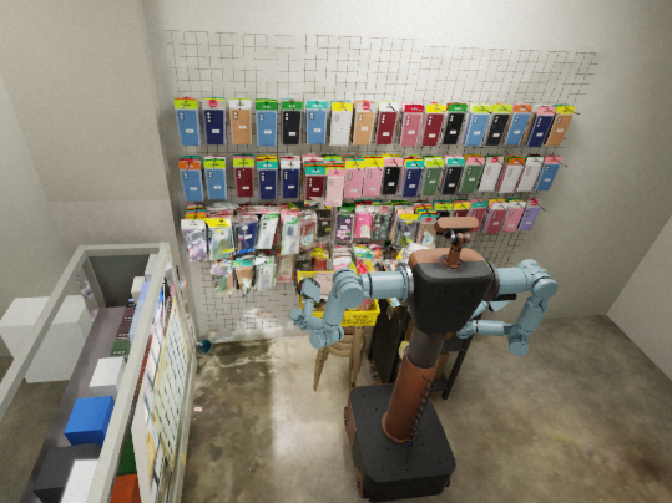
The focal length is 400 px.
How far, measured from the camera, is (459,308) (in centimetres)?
156.4

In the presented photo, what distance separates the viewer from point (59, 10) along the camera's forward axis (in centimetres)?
149.3

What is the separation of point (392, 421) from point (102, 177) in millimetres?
1888

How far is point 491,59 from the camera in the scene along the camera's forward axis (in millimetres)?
2026

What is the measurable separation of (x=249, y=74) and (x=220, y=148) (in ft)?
1.338

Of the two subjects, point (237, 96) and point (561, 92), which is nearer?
point (237, 96)

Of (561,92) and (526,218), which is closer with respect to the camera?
(561,92)

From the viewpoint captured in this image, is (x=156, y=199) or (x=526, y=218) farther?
(x=526, y=218)

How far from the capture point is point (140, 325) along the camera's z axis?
1.597 meters

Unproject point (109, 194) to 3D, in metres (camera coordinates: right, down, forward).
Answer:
(-1.146, -0.287, 1.982)

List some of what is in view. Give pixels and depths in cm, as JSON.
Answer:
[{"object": "hanging pack", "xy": [383, 218], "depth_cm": 233.8}, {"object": "yellow plastic crate", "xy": [375, 310], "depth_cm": 216.8}]

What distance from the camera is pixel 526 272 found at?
1.637 m

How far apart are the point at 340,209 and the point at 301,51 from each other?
84.4 cm

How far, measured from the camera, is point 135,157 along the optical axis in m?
1.893

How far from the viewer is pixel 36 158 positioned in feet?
5.943

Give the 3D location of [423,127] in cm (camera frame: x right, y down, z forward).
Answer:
(45.1, -64.6, 210.3)

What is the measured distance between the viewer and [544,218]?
8.986 ft

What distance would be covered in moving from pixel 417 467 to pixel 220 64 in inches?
84.59
